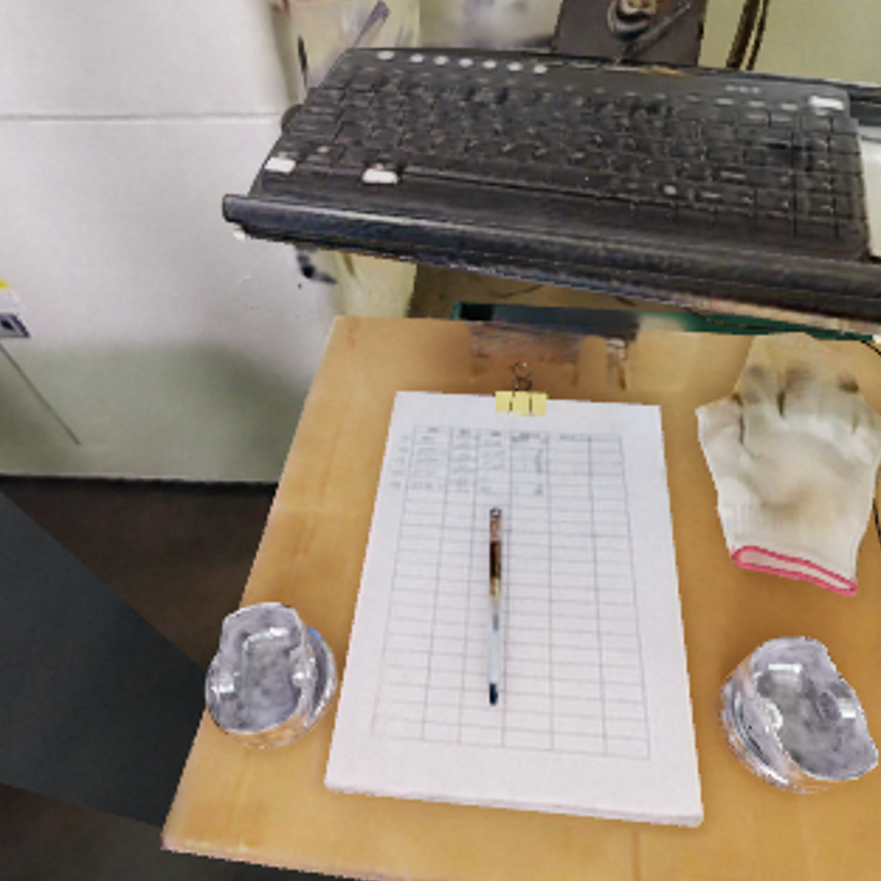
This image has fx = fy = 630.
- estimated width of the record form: 21.3cm
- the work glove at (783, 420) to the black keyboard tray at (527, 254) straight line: 26.9cm
